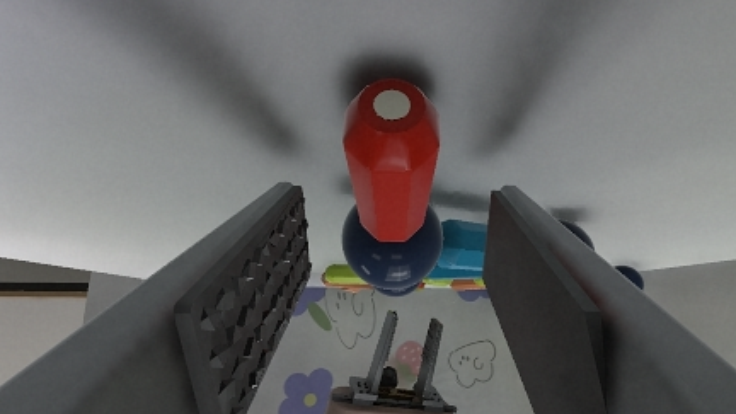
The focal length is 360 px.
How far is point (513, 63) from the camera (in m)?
0.061
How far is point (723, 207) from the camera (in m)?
0.148
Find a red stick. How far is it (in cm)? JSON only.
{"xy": [389, 161], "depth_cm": 6.0}
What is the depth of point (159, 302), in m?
0.041
